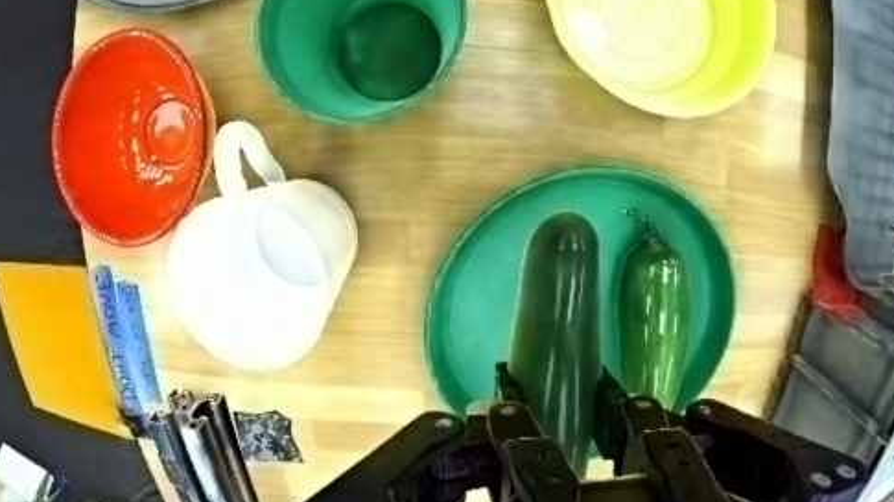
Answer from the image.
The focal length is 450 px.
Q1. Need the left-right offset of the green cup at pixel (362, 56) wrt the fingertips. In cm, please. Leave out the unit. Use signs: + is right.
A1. -8.4

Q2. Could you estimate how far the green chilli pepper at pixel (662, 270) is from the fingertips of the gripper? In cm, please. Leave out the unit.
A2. 9.2

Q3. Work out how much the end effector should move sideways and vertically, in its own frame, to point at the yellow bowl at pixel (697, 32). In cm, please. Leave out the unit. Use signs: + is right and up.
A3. (9.9, 16.6)

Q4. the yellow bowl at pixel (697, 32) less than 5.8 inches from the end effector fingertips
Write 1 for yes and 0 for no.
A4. 0

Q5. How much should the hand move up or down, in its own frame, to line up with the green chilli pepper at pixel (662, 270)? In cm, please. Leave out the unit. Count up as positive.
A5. 3.3

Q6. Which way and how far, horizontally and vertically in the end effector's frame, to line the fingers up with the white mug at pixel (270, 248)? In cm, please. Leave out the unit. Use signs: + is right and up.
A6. (-14.2, 4.2)

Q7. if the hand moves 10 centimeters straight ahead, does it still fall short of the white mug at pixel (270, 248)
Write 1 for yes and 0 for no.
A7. 0

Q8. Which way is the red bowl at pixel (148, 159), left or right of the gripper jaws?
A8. left

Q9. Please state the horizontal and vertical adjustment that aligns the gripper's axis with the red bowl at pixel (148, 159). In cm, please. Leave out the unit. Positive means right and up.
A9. (-22.1, 9.9)

